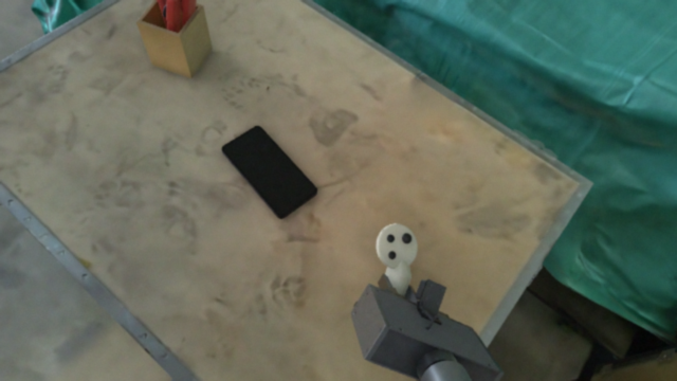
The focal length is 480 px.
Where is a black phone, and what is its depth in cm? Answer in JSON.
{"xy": [256, 152], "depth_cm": 78.8}
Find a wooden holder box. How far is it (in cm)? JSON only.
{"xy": [176, 47], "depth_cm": 79.9}
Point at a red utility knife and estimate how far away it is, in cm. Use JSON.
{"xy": [174, 18], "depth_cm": 76.0}
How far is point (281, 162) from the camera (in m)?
0.784
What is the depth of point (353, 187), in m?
0.783
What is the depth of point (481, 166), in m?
0.822
